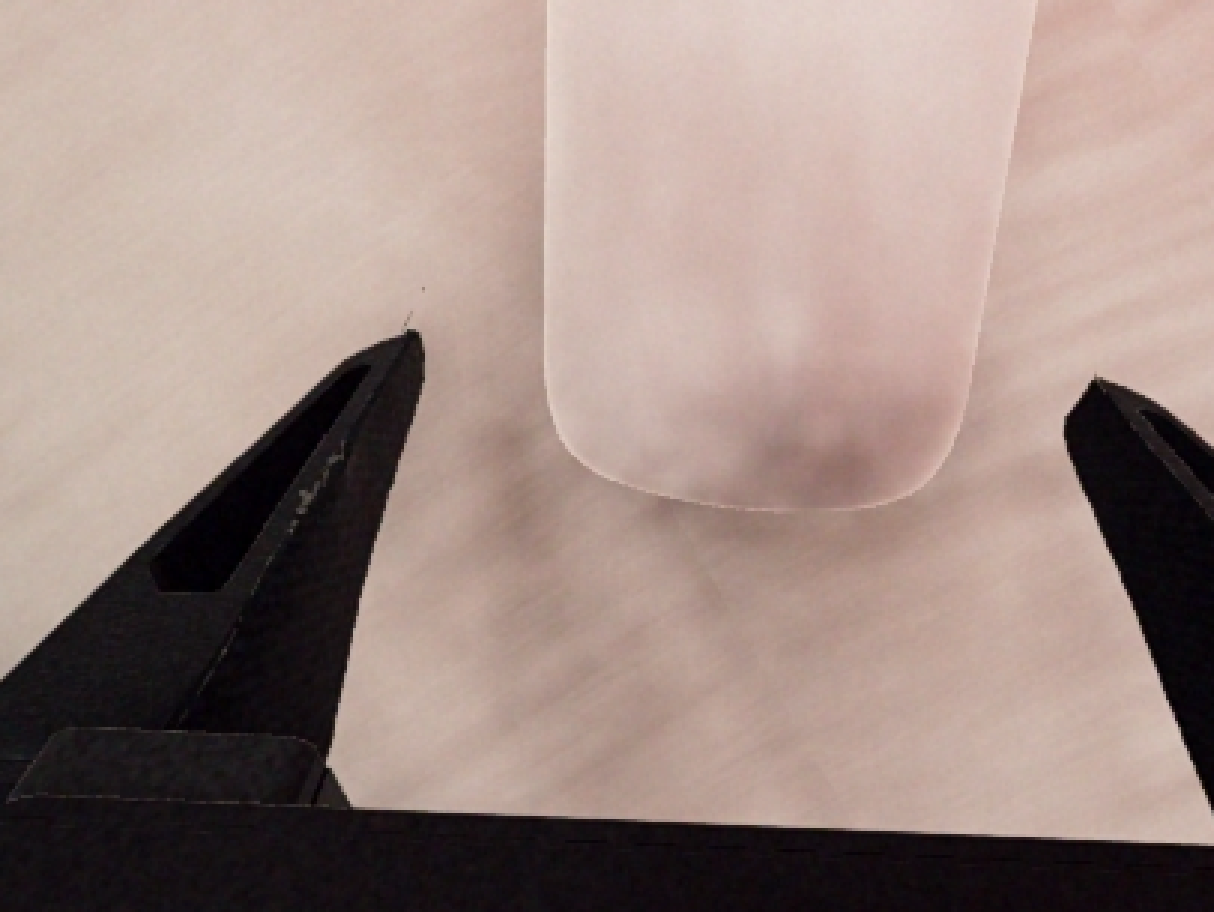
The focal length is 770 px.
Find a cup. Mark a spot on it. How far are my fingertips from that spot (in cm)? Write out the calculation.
Where the fingertips would meet: pixel (755, 404), depth ≈ 12.0 cm
Cup: pixel (707, 151), depth ≈ 9.2 cm
Forward = object depth − fingertip depth = 9.2 − 12.0 = -2.8 cm
Right of the fingertips ≈ -0.8 cm
Down from the fingertips ≈ -3.1 cm
Total distance = √(forward² + right² + down²) = √((-2.8)² + (-0.8)² + (-3.1)²) = 4.3 cm
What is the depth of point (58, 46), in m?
0.158
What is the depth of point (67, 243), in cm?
16.2
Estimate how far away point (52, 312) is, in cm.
16.3
